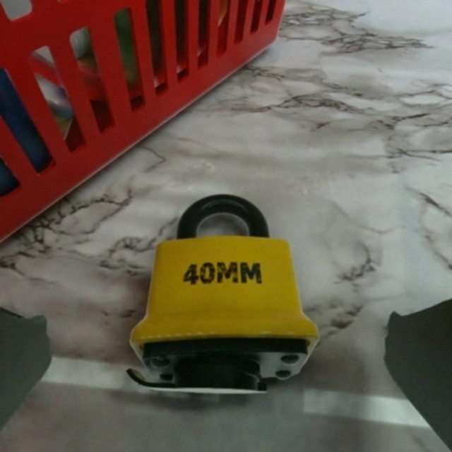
[request] sideways move needed to align with the red plastic basket located at (248,34)?
[reply] 0.012 m to the right
[request] Do I correct left or right to get aligned with the spot at pixel (60,51)?
[reply] Left
[request] I'm trying to aim at the spot at pixel (106,47) — tell me the sideways and up/down shift.
[reply] 0.041 m to the left / 0.078 m up
[request] Give me the side offset to the spot at pixel (331,88), measured from the fingertips.
[reply] 0.061 m to the right
